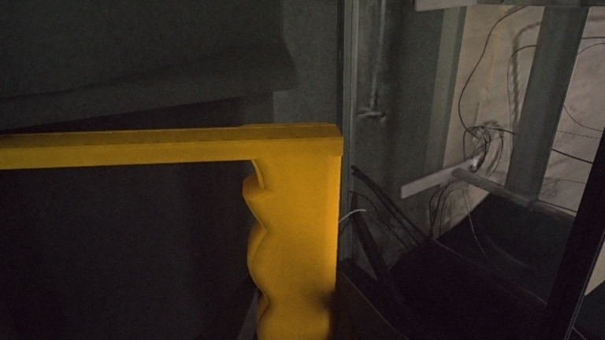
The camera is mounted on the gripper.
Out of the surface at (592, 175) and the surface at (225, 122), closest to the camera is the surface at (225, 122).
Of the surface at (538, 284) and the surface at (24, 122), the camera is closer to the surface at (24, 122).
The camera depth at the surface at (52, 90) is 3.1 in.
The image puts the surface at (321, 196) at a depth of 3.4 in.
